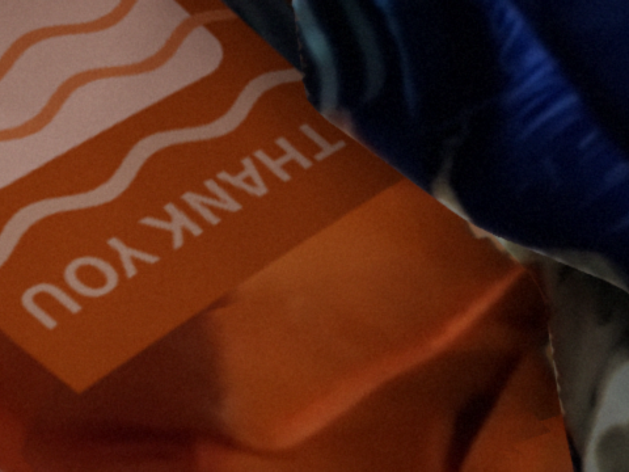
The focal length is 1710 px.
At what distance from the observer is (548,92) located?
1.538 ft

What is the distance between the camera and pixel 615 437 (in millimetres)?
533

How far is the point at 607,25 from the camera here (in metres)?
0.470

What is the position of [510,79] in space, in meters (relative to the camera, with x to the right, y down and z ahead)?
(0.054, -0.043, 0.469)

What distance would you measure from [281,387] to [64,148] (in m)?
0.098

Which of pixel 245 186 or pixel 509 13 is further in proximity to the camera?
pixel 245 186

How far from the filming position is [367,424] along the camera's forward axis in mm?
537

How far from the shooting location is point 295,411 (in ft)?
1.733

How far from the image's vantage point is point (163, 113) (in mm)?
522

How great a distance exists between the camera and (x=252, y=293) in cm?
52.3

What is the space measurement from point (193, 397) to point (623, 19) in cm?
17.0

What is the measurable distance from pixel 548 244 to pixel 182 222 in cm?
11.1

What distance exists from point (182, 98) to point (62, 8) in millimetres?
46

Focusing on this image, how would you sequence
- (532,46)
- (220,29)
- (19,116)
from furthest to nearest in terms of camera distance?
1. (220,29)
2. (19,116)
3. (532,46)

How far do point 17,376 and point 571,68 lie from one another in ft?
0.602

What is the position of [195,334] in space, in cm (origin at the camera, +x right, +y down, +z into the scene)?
(-3.6, 3.0, 51.6)

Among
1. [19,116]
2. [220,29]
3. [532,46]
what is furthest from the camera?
[220,29]

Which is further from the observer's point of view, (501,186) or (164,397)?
(164,397)

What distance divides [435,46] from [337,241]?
9.0cm

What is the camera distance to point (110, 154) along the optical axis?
1.681 feet

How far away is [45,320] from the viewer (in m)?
0.503

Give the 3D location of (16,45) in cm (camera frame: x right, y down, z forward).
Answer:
(-9.0, -5.7, 51.2)
